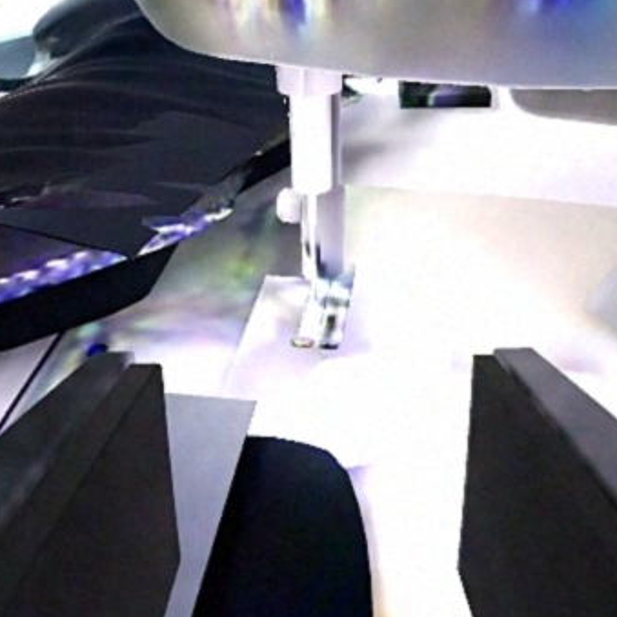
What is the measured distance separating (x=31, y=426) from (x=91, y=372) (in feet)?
0.043

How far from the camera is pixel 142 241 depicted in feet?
0.467

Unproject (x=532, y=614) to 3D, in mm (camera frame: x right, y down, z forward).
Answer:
(15, 21, 45)

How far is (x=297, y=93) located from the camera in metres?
0.114

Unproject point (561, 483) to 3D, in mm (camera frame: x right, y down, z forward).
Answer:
(15, 10, 41)

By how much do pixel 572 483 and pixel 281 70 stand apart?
0.297 feet

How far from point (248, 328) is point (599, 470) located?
12.3 centimetres

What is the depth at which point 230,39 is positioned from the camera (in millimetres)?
92

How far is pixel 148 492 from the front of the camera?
6.0cm

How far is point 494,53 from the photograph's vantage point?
0.082 metres

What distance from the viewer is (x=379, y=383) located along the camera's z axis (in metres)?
0.144

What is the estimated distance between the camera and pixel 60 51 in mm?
251

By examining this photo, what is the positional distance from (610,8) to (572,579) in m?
0.065

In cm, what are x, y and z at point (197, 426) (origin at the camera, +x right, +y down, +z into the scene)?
(-2.0, 2.1, 12.5)

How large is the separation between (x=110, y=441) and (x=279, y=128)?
16.3 cm

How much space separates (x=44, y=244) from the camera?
14.4 centimetres

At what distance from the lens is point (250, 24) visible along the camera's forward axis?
8.9 centimetres

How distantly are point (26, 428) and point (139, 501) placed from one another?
0.040 feet
